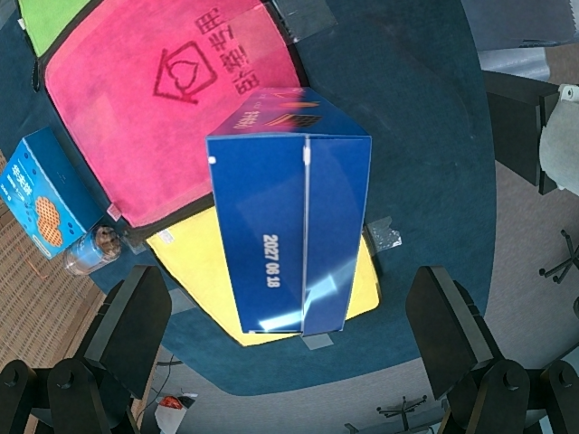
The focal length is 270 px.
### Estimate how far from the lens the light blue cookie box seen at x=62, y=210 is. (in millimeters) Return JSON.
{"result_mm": 277}

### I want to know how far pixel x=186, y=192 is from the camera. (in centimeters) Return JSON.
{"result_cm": 32.2}

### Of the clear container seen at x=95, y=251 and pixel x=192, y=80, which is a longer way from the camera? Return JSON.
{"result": "clear container seen at x=95, y=251"}

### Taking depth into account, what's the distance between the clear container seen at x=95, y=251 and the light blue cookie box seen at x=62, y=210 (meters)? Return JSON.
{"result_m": 0.075}

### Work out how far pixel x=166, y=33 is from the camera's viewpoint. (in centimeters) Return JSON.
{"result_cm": 22.2}

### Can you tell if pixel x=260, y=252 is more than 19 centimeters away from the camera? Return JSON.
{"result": false}

